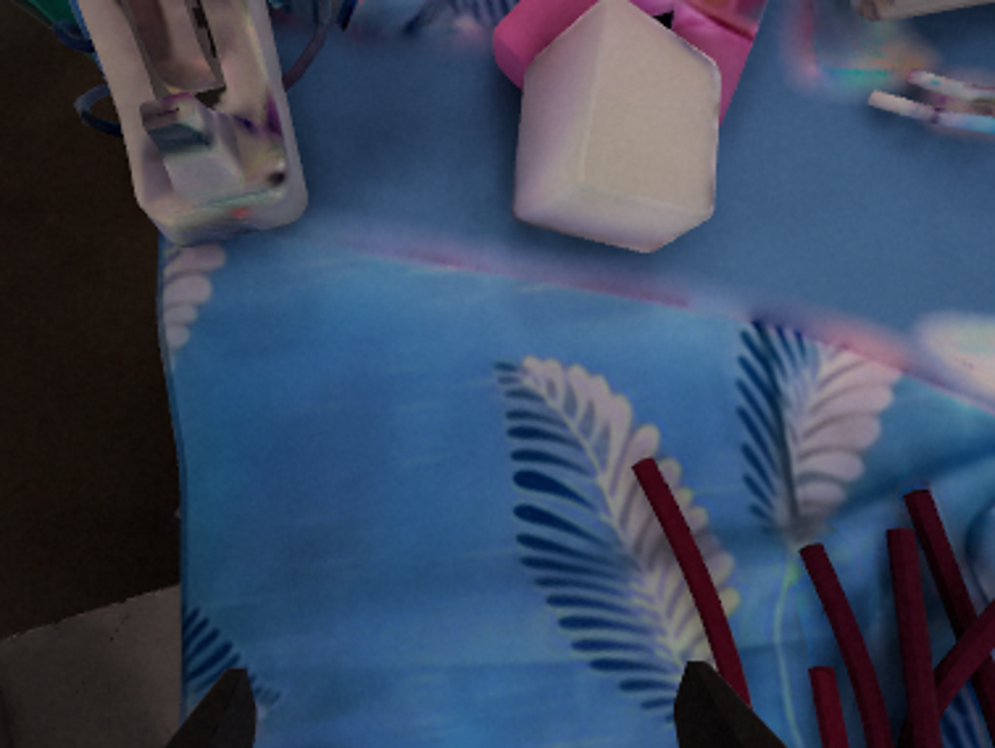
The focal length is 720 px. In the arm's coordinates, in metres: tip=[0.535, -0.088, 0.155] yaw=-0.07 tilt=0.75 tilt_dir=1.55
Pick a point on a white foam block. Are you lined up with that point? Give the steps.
White foam block: pixel (609, 169)
Where the gripper would land if lowered vertically: (470, 610)
Offset right in the image ~ 0.040 m
Offset up in the image ~ 0.122 m
Image right, in the arm's axes = (cos(yaw), sin(yaw)) = (cos(-0.07), sin(-0.07)) = (0.998, -0.070)
Image up, in the arm's axes = (-sin(yaw), cos(yaw)) = (0.070, 0.998)
Move = offset right * image right + offset up * image up = 0.040 * (0.998, -0.070) + 0.122 * (0.070, 0.998) = (0.048, 0.119) m
Goal = tip + move = (0.535, -0.088) + (0.048, 0.119) = (0.583, 0.031) m
Length of the move = sqrt(0.048**2 + 0.119**2) = 0.128 m
Lined up (within 0.02 m)? 0.128 >= 0.02, so no
